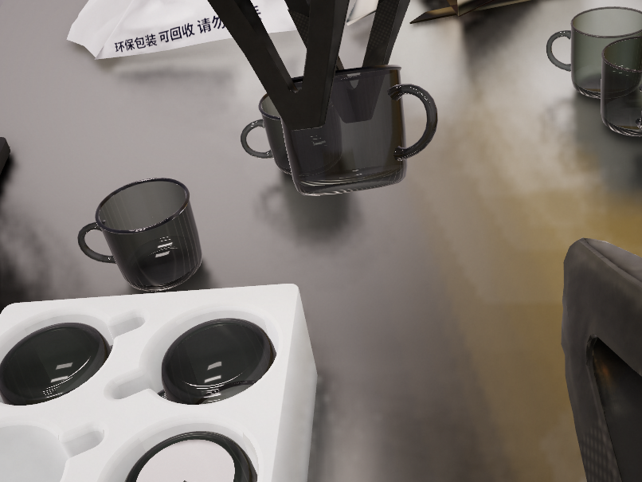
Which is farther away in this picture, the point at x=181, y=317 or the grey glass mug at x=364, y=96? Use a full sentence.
Of the point at x=181, y=317 and the grey glass mug at x=364, y=96, the one farther from the camera is the point at x=181, y=317.
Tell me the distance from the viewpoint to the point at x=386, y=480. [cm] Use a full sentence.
The z-distance from the camera to the point at x=386, y=480 is 33.7 cm.
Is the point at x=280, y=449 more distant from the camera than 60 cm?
no
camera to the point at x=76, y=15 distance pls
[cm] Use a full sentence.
The depth of the point at x=76, y=15 is 89.1 cm.
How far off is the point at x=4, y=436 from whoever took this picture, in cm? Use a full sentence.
The z-distance from the camera to the point at x=4, y=436 is 32.4 cm.
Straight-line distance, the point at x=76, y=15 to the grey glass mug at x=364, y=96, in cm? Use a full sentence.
The distance from the point at x=76, y=15 to the grey glass mug at x=364, y=96 is 68.0 cm.
